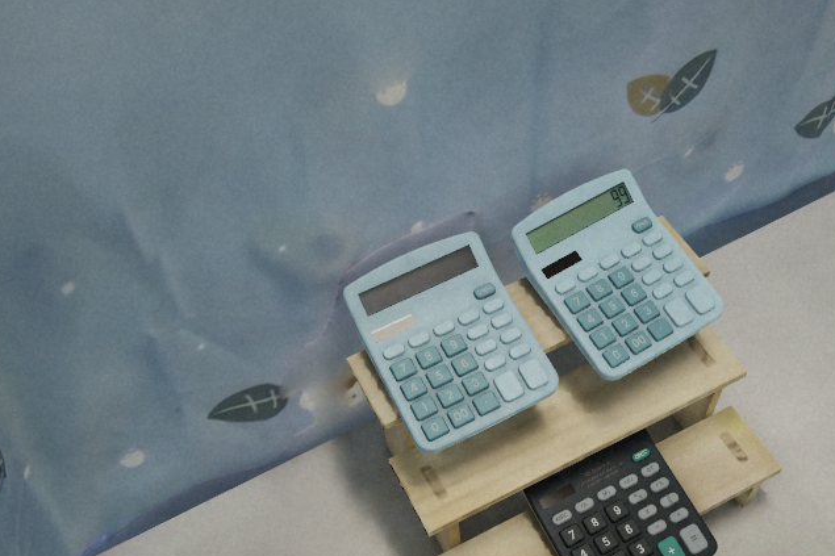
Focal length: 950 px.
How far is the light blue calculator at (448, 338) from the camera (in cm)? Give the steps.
Actual size ≈ 15.1 cm
Opposite edges: (404, 253), (494, 424)
Apparent size = sqrt((494 - 404)^2 + (424 - 253)^2) = 193 px
Depth = focal length * actual size / apparent size = 950 * 15.1 / 193 = 74.3 cm
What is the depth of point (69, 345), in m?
0.656
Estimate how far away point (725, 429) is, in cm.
83.2
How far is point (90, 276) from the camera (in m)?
0.618
